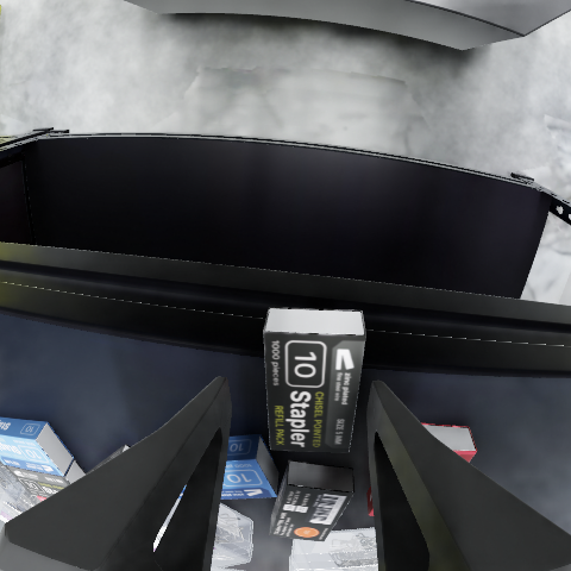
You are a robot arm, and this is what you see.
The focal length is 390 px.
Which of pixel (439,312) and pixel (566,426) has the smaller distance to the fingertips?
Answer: pixel (439,312)
